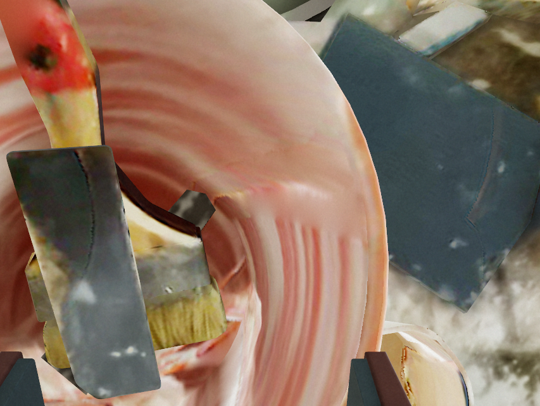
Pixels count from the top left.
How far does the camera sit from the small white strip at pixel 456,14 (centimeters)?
36.8 cm
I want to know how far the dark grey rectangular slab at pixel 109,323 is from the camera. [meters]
0.262 m
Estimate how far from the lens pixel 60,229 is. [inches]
9.3 in
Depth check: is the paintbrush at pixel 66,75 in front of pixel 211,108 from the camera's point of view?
Yes
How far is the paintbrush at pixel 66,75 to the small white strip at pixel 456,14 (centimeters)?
28.8 cm
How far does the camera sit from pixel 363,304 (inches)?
6.0 in
